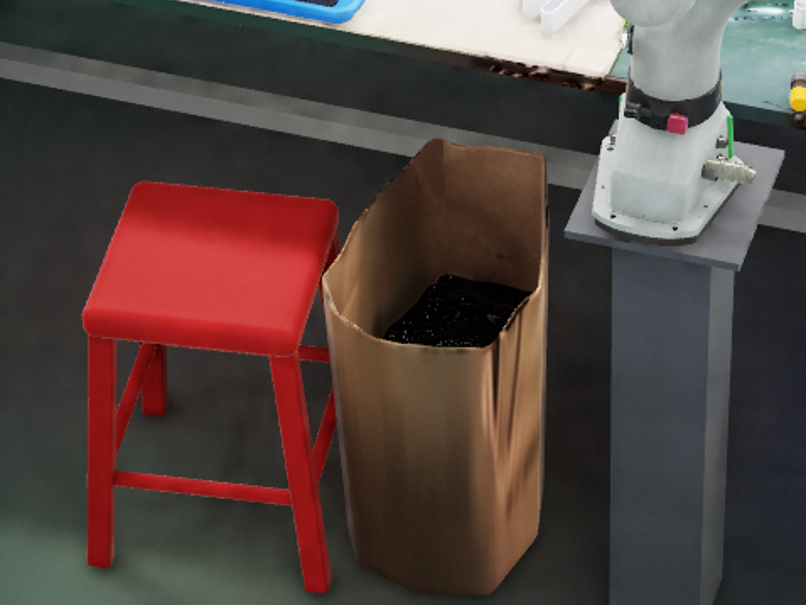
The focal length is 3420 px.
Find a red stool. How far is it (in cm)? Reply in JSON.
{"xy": [204, 283], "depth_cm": 465.5}
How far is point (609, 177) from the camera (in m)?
4.32
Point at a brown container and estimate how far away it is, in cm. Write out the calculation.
Position in the image: (435, 321)
Edge pixels: (429, 594), (438, 138)
Apparent span = √((438 − 429)² + (594 − 138)²) = 456 px
Physical span ≈ 64.7 cm
Depth = focal length × physical span ÷ apparent span = 3420 × 64.7 ÷ 456 = 485.2 cm
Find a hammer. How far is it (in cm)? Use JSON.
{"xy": [798, 105], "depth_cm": 445.3}
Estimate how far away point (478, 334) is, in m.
4.87
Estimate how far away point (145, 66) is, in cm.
578.2
